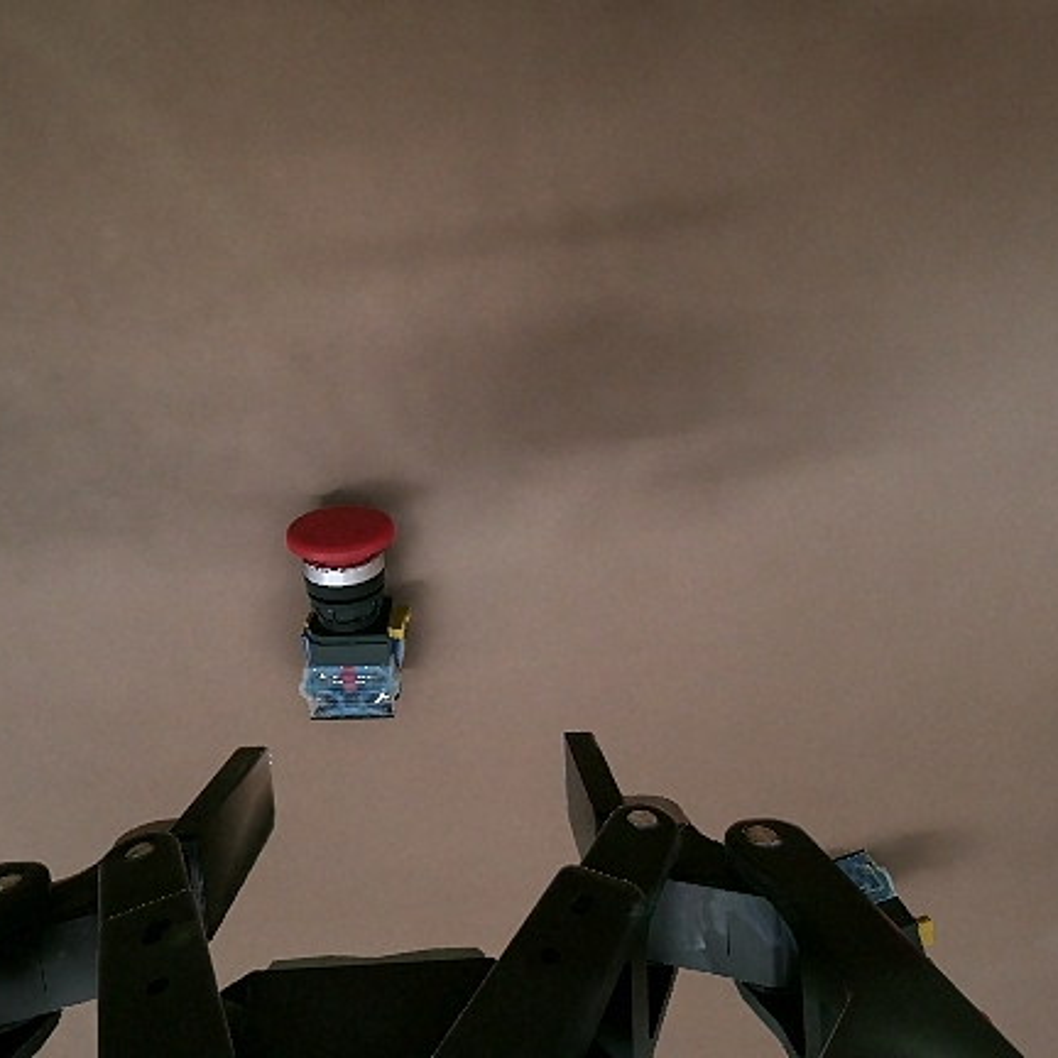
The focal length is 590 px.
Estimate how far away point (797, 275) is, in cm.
20.4
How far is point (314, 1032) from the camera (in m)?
0.07
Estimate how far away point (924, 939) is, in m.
0.28
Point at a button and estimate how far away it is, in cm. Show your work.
Pixel: (366, 669)
Edges: (341, 505), (360, 719)
Size in the image = √((360 - 341)² + (719 - 505)²) = 215 px
Real size ≈ 8.4 cm
Depth = focal length × real size / size in the image = 590 × 8.4 / 215 = 23.1 cm
